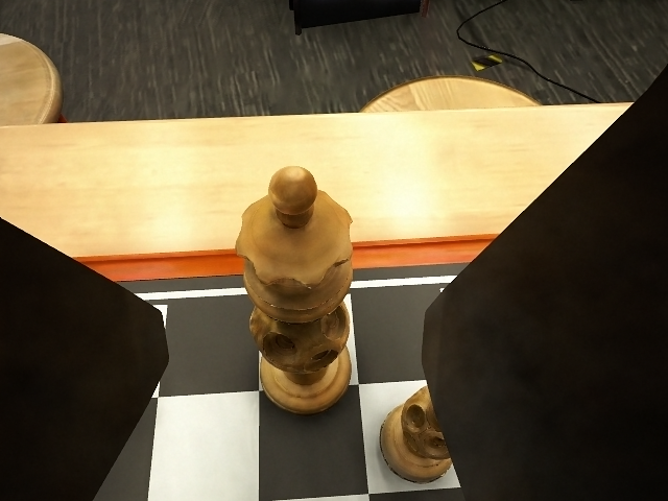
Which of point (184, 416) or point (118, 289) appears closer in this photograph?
point (118, 289)

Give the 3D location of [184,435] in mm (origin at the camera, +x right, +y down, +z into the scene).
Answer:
(-57, 70, 193)

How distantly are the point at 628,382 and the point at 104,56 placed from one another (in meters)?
2.041

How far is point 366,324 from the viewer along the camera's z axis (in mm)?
215

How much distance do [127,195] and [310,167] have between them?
3.90 inches

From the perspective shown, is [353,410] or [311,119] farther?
[311,119]

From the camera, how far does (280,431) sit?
19.4cm

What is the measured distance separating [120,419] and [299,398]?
0.115m

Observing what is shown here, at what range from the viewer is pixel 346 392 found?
0.201 meters

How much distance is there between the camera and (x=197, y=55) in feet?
5.838

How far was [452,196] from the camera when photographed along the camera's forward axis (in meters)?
0.273

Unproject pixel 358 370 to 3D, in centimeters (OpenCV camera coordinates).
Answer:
(1.0, 4.8, 20.6)

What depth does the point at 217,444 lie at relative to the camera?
19.1 cm

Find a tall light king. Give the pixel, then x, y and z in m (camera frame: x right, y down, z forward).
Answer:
(291, 286), at (-0.010, 0.008, 0.118)

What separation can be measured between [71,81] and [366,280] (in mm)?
1833

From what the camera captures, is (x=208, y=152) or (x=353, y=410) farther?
(x=208, y=152)

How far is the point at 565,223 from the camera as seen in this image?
42 millimetres

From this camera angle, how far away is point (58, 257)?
0.062 m
